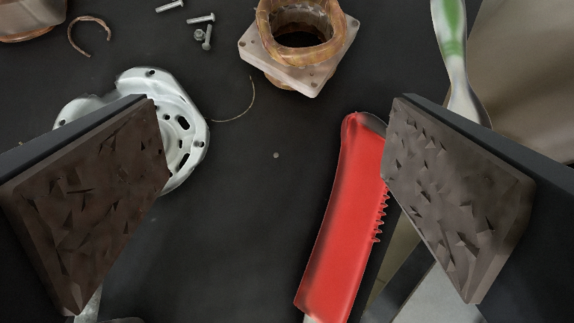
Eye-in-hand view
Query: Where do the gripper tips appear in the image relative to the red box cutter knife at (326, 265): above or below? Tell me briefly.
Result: The gripper tips appear above the red box cutter knife at (326, 265) in the image.
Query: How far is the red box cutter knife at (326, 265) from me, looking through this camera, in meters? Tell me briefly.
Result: That's 0.172 m.
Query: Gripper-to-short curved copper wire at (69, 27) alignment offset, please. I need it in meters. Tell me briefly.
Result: Move 0.166 m left and 0.024 m up.
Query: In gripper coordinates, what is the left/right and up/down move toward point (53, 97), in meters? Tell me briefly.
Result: Go 0.169 m left and 0.023 m down.
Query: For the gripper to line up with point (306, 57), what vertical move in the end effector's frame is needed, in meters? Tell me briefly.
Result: Go 0.009 m up.
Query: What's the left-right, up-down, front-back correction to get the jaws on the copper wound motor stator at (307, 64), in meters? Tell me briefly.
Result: 0.022 m right, 0.003 m up and 0.121 m forward, gripper frame.
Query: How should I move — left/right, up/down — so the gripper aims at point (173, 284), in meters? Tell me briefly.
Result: 0.068 m left and 0.122 m down, roughly.
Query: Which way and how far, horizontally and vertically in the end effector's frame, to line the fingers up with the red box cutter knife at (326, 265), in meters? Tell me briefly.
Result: Shift 0.029 m right and 0.104 m down.
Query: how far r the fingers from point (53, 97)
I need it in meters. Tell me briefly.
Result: About 0.222 m.
